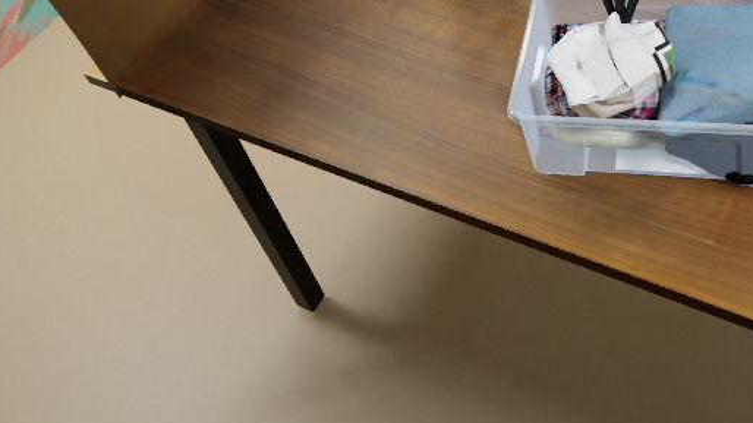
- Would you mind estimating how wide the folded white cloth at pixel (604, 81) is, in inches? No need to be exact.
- about 6 inches
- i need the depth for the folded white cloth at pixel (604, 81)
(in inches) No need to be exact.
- about 43 inches
